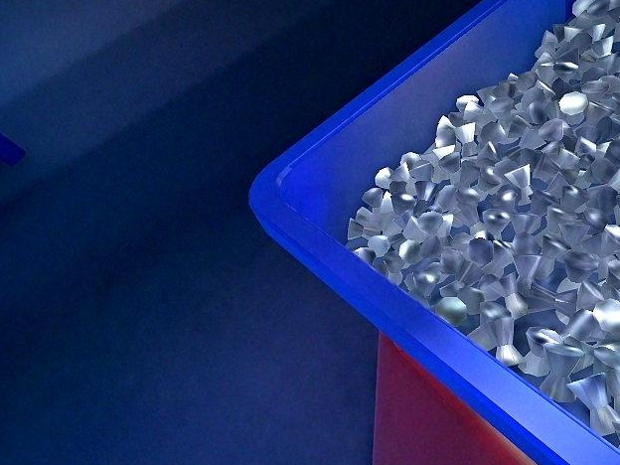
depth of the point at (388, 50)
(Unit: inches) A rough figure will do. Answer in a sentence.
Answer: From the lens, the point at (388, 50) is about 54 inches away.
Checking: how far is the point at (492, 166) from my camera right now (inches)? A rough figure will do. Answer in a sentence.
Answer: The estimated depth of the point at (492, 166) from the camera is 10 inches.
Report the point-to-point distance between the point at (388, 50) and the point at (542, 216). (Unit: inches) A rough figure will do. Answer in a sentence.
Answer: Taking depth into account, the point at (388, 50) and the point at (542, 216) are 49 inches apart.
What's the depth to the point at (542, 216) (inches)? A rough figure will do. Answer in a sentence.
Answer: From the viewpoint of this photo, the point at (542, 216) is 10 inches away.
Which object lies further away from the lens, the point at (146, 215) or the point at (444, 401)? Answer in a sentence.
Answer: For the point at (146, 215) versus the point at (444, 401), the deeper object is the point at (146, 215).
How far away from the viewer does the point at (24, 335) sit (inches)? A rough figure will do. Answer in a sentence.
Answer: Along the camera's viewing axis, the point at (24, 335) is 42 inches out.
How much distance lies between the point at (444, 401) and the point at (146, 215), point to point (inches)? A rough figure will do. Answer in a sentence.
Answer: distance from the point at (444, 401) to the point at (146, 215) is roughly 43 inches
